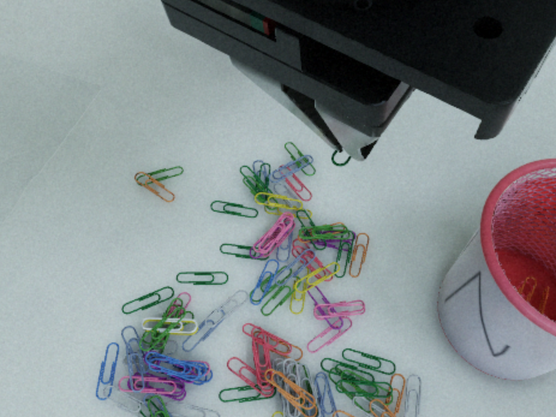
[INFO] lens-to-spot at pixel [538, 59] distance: 10.4 cm
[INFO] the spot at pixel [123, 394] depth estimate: 29.6 cm
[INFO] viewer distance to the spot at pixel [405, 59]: 10.7 cm
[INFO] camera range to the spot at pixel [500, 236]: 31.9 cm
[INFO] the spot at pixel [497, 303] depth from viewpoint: 24.8 cm
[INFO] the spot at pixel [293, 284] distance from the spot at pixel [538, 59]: 24.1 cm
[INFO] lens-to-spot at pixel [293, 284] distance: 32.9 cm
